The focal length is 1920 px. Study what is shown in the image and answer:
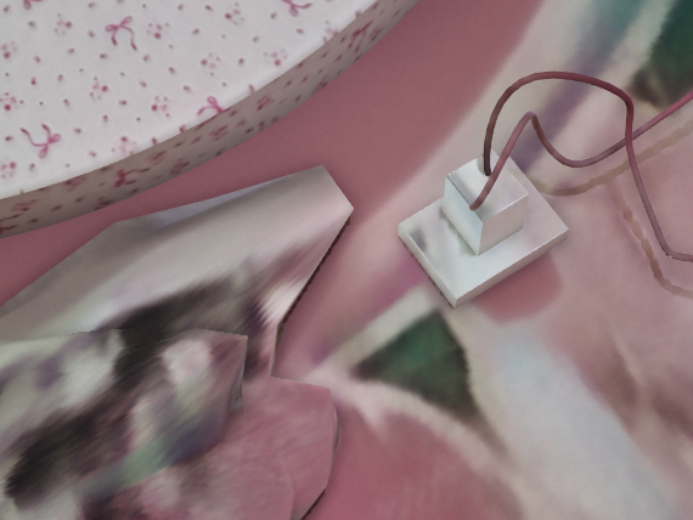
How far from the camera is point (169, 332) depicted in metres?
1.344

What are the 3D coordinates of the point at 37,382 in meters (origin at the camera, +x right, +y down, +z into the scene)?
(-0.213, 0.084, 1.319)

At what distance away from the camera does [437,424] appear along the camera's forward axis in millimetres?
1345

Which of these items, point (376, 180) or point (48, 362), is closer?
point (48, 362)

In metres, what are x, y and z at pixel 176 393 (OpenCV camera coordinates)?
(-0.116, 0.091, 1.315)

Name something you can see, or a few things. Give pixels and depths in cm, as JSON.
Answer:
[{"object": "white electrical block", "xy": [482, 192], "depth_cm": 129.5}]

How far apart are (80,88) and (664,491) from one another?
1.652 ft

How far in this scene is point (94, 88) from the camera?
138.3cm

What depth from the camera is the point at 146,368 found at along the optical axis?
4.336ft

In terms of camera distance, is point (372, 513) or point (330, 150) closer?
point (372, 513)

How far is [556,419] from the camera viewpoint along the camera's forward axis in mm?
1347

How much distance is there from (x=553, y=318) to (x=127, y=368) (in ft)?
1.010

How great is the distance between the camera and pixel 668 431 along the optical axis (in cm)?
134.4

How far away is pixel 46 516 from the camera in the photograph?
127.5cm

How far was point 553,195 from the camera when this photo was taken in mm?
1422

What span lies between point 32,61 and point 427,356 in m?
0.358

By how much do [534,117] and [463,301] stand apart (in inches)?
6.01
